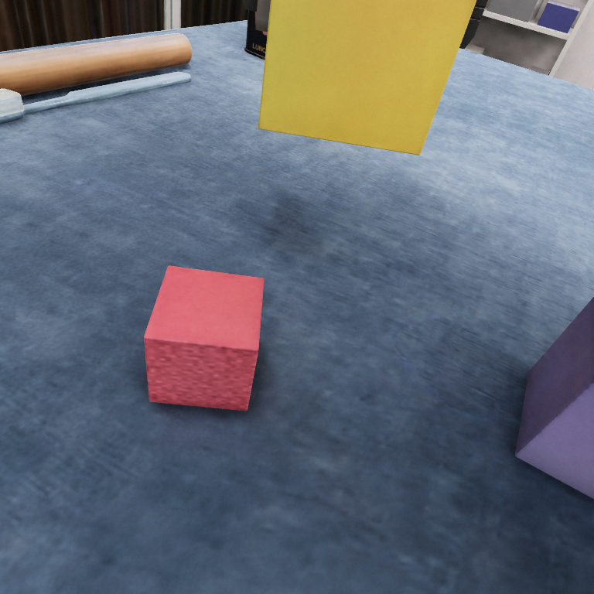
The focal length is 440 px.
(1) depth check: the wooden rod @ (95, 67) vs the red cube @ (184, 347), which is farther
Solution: wooden rod
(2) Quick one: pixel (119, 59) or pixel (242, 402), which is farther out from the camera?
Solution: pixel (119, 59)
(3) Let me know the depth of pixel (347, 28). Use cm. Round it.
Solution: 15
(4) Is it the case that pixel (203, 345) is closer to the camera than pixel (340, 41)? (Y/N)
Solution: Y
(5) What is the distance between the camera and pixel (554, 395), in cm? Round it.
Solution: 16
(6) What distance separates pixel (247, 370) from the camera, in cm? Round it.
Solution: 14
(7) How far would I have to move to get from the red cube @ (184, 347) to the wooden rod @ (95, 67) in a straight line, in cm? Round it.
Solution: 30
